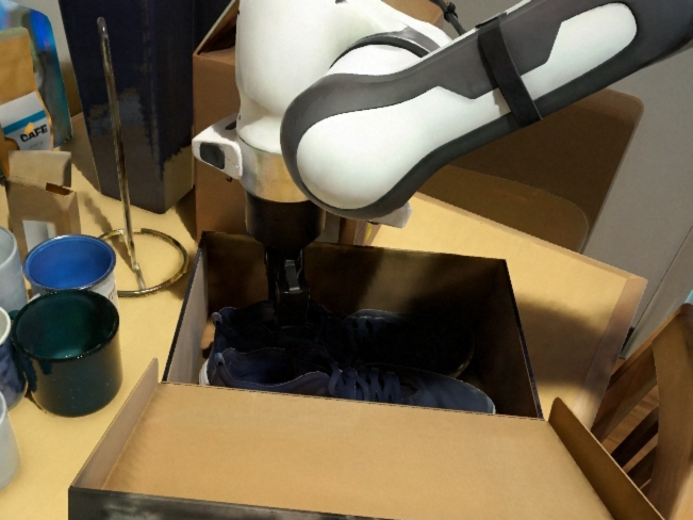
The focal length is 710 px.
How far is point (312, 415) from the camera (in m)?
0.57
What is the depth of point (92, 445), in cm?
70.3
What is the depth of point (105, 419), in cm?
72.8
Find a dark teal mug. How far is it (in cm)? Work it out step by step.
Pixel: (53, 344)
Opposite edges: (53, 290), (93, 413)
Span in the image = √((93 - 53)² + (413 - 290)²) = 129 px
True span ≈ 13.3 cm
Distance from the camera = focal length × true span / span in the image = 710 × 13.3 / 129 = 73.2 cm
